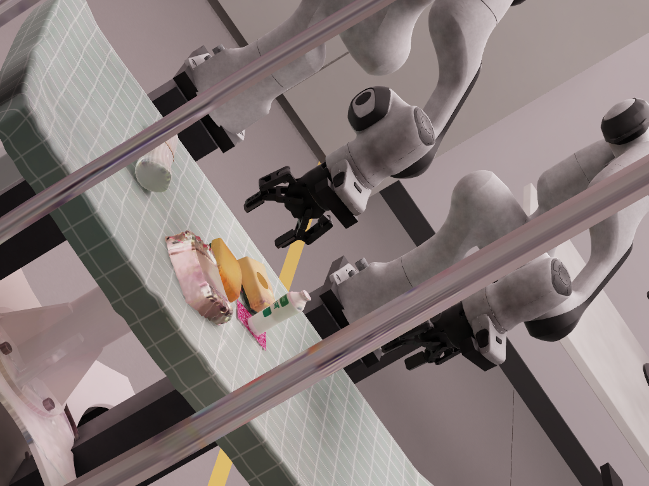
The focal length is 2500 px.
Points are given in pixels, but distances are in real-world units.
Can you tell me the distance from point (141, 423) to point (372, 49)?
2.901 feet

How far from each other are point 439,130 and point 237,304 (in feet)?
1.504

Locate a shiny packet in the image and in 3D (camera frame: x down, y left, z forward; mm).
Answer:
(203, 281), at (63, 199, 4119)

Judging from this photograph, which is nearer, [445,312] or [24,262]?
[445,312]

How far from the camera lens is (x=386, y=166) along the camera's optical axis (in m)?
4.156

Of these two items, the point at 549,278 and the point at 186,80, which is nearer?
the point at 549,278

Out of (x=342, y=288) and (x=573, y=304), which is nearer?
(x=573, y=304)

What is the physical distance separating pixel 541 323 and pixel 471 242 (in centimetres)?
38.6

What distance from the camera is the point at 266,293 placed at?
4.369 m

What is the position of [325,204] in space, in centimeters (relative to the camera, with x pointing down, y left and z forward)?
(-6.5, -0.2, 414.8)

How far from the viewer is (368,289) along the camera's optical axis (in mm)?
4760

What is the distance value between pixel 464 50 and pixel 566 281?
1.414ft

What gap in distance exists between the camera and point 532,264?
4273 millimetres

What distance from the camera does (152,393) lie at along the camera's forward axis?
492.8 centimetres

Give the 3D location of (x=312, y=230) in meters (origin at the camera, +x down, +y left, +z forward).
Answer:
(-0.022, 0.020, 4.277)

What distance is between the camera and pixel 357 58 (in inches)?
181.68

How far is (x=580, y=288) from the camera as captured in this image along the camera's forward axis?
439.5cm

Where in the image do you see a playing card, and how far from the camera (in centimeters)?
(241, 312), 431.1 centimeters

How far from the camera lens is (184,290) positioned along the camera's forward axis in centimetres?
411.1
